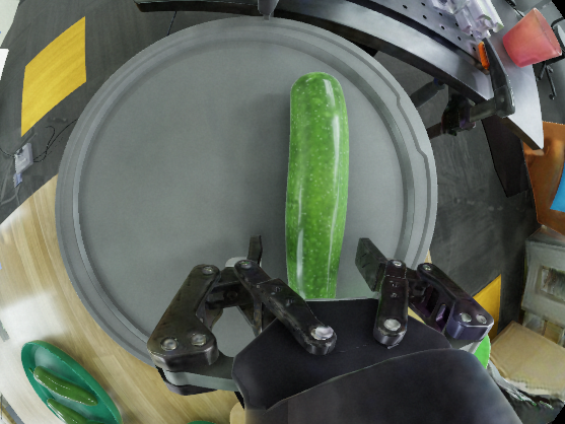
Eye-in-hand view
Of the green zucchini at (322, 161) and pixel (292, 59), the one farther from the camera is pixel (292, 59).
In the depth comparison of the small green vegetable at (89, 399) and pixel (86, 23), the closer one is the small green vegetable at (89, 399).
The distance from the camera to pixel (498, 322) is 110.5 centimetres.
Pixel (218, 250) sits 18.2 centimetres from the camera.
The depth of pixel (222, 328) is 18.5 centimetres.
